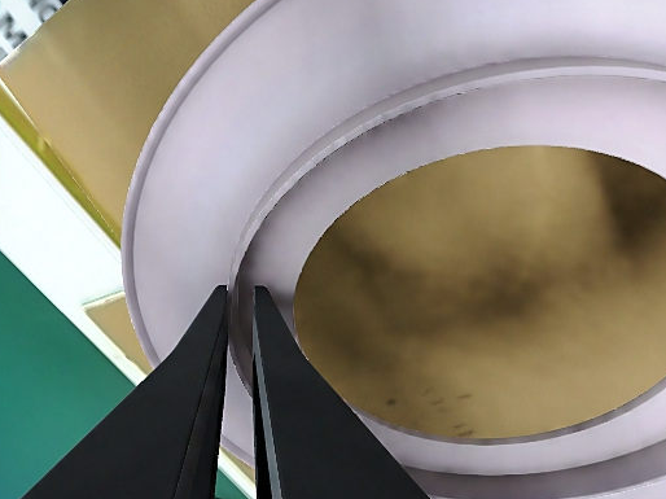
> how about the point at [329, 51], is it farther than 3.7 cm from the camera
Write 1 for yes and 0 for no.
1
> How far back from the lens is the point at [349, 38]? Round it.
The point at [349, 38] has a depth from the camera of 7 cm.
> What margin of depth does the point at [483, 180] have over the point at [483, 47]? Round it.
Taking the point at [483, 47] as the reference, the point at [483, 180] is farther away by 9 cm.
> Can you tell how far the point at [60, 425] is from the camera? Round it.
From the lens, the point at [60, 425] is about 29 cm away.
> Let me know the depth of the point at [57, 449]. Round it.
Looking through the camera, the point at [57, 449] is about 30 cm away.
> Find the real distance, not the image one, between the point at [60, 425] and the point at [483, 47]. Round it.
Measured point to point, the point at [60, 425] and the point at [483, 47] are 35 cm apart.
> Estimate the distance from the camera to the point at [95, 285]. Round it.
In camera coordinates, the point at [95, 285] has a depth of 20 cm.
> Distance from the point at [95, 285] to the point at [57, 449]? Round it.
Straight-line distance, the point at [57, 449] to the point at [95, 285]: 19 cm.
